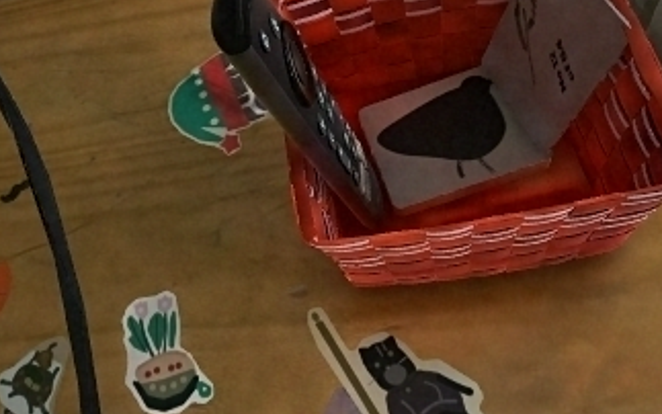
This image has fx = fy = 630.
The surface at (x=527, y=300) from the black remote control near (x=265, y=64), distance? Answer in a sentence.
The estimated distance from the black remote control near (x=265, y=64) to the surface at (x=527, y=300) is 17.3 centimeters.
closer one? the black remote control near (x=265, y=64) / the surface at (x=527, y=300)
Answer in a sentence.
Of the black remote control near (x=265, y=64) and the surface at (x=527, y=300), the shallower in depth is the black remote control near (x=265, y=64).
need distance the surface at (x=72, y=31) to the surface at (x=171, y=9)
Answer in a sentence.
The surface at (x=72, y=31) and the surface at (x=171, y=9) are 7.1 centimeters apart.
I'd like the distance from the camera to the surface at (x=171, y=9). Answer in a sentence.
The surface at (x=171, y=9) lies at roughly 39.6 centimeters from the camera.
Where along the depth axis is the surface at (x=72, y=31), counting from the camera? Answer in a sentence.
As far as I can tell, the surface at (x=72, y=31) is 40.3 centimeters from the camera.
